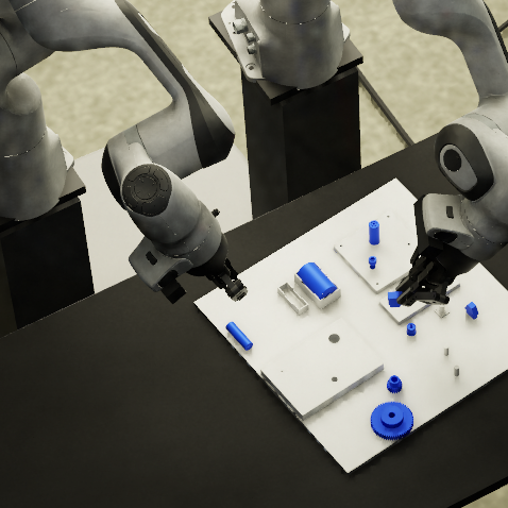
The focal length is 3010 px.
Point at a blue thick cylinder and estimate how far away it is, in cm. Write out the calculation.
Pixel: (309, 271)
Endpoints: (301, 266), (329, 294)
Size in the image = √((329 − 301)² + (294 − 266)²) = 40 px
Actual size ≈ 6.0 cm
Distance from the camera = focal length × actual size / size in the image = 3010 × 6.0 / 40 = 451.5 cm
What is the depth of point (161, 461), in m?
4.355
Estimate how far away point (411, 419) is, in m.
4.364
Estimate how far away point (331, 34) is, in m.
4.733
